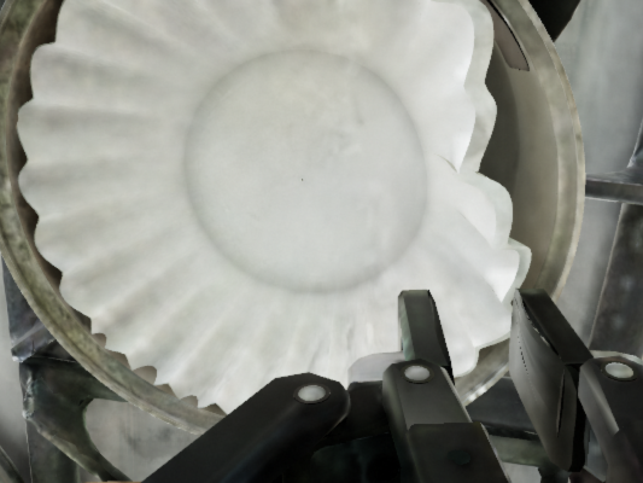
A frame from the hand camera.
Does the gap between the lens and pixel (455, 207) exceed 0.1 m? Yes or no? Yes.
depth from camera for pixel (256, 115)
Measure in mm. 242 mm.
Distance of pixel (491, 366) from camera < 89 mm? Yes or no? No.
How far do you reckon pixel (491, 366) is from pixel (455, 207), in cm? 4.7 cm.
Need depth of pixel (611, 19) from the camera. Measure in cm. 26.8 cm.
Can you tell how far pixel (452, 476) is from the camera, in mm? 90 mm.
